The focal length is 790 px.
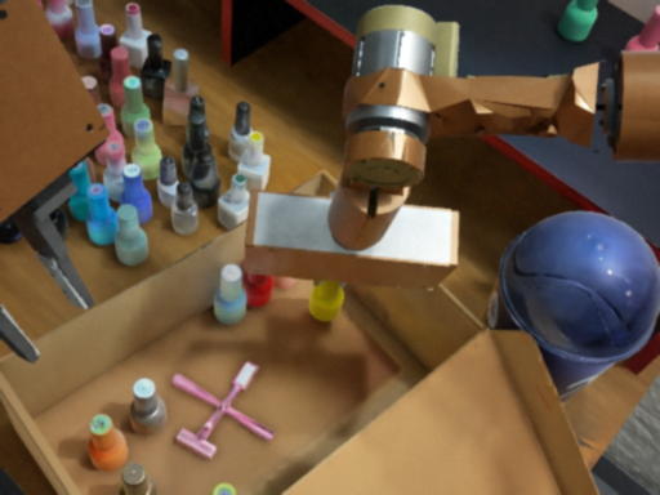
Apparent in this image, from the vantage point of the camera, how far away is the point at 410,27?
45.0 cm

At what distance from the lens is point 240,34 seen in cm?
95.4

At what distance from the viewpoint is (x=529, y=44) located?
817mm

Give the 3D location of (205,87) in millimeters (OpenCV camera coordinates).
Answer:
(-150, -194, 960)

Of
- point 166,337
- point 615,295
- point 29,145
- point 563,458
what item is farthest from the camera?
point 166,337

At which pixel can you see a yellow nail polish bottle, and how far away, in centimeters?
(322, 311), 75.7 centimeters

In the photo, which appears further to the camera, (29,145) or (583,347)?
(583,347)

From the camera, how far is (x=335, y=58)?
101.5 cm

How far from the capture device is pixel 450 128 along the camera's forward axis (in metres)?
0.461

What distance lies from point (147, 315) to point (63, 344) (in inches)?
3.30

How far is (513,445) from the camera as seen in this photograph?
688 millimetres

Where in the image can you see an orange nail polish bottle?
(102, 462)

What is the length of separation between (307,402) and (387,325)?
11.8 cm

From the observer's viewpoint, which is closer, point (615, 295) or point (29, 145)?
point (29, 145)

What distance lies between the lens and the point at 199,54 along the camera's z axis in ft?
3.241

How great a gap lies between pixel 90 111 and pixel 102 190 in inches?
14.78

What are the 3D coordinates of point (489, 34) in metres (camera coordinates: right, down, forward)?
(0.164, -0.220, 0.818)

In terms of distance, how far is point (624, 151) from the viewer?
41.6cm

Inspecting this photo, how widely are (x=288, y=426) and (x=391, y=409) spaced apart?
0.484 feet
